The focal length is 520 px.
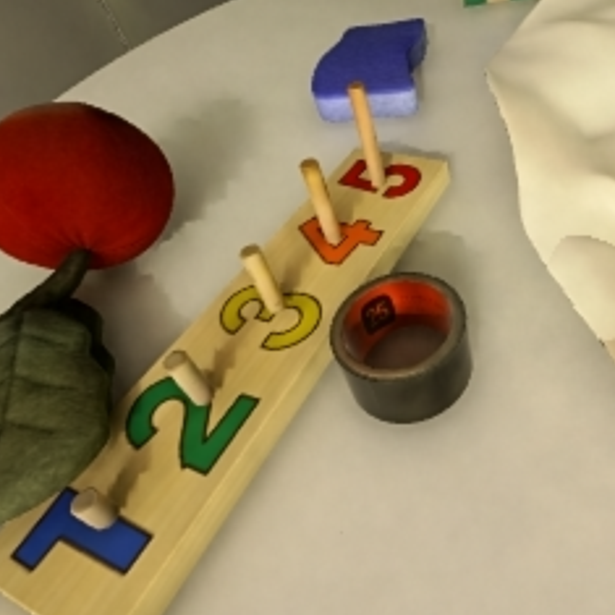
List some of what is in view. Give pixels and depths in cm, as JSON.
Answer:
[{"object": "blue block", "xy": [396, 43], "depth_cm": 34.2}, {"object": "tape roll", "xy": [412, 386], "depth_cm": 16.0}, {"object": "wooden number board", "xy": [234, 354], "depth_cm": 20.5}, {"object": "red round toy", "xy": [92, 168], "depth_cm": 23.9}]

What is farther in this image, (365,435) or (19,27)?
(19,27)

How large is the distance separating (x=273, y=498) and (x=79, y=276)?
141 mm

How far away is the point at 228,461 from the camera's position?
177 millimetres

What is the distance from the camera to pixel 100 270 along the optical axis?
28.8 centimetres

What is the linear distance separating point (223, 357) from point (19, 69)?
2.110 feet

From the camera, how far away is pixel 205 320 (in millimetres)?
221

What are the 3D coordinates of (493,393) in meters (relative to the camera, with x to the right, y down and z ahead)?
(0.065, 0.030, 0.173)

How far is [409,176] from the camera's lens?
0.804 feet

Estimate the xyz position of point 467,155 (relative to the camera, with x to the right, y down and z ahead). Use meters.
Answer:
(0.088, -0.083, 0.265)

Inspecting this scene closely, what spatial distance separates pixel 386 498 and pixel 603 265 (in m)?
0.10

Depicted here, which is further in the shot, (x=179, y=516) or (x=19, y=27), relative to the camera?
(x=19, y=27)

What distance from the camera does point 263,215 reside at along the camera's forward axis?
28.1cm

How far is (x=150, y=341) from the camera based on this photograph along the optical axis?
0.799ft

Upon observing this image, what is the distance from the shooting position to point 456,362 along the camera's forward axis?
0.16 meters

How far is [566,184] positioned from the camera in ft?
0.56

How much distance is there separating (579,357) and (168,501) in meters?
0.14
